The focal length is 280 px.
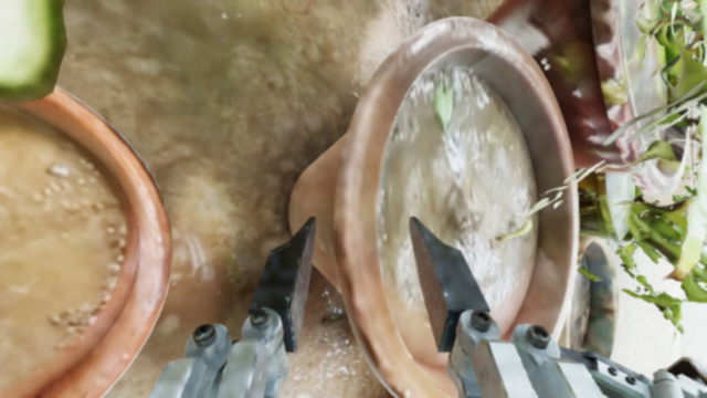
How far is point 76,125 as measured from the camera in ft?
0.471

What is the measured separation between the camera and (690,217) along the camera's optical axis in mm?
222

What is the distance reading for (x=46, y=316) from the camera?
0.491 feet

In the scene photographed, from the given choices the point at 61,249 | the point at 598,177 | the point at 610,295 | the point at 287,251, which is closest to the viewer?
the point at 287,251

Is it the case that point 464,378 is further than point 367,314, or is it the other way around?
point 367,314

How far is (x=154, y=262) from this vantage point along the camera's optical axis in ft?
0.512

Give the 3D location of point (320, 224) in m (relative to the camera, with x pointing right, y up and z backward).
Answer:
(-0.024, -0.020, -0.214)

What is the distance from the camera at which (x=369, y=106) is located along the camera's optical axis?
133 millimetres

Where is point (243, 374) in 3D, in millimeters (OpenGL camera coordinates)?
(-22, -35, -57)

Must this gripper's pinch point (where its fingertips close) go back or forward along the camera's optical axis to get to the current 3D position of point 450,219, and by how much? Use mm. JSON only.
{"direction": "forward", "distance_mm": 65}

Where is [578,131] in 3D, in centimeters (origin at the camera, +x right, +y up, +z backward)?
(23.1, 7.0, -29.2)

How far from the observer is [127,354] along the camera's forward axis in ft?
0.482

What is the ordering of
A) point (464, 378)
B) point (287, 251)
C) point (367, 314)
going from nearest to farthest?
1. point (464, 378)
2. point (287, 251)
3. point (367, 314)

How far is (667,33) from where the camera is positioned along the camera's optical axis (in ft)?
1.301

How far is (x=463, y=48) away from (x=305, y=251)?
161 millimetres

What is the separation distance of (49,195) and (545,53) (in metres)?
0.402

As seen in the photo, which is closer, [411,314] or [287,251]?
[287,251]

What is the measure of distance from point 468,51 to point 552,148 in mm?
141

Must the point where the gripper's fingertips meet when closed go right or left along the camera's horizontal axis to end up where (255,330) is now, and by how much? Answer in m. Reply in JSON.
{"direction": "left", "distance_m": 0.029}

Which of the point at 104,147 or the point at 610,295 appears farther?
the point at 610,295

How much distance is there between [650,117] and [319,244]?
0.425 m

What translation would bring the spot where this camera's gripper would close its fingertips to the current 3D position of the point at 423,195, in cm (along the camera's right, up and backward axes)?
(4.3, 1.3, -5.3)

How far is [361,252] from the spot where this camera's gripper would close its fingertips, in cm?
1.7

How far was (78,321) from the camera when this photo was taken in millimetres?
157

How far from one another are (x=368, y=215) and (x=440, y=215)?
0.086 m

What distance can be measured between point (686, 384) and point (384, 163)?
0.238m

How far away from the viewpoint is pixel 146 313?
151mm
